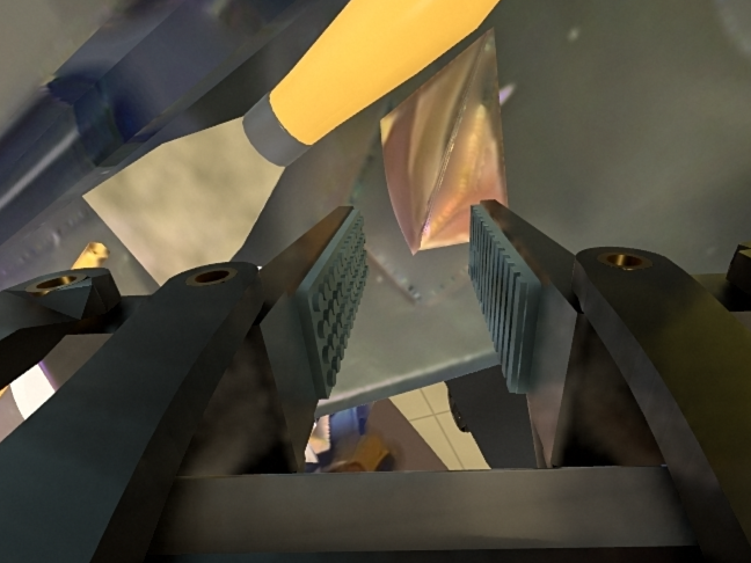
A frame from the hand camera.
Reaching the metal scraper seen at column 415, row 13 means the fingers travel 0.0 inches to the left, 2.3 inches up and 0.3 inches forward.
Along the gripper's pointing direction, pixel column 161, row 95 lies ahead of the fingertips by 1.5 inches.
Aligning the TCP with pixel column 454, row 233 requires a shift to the right.
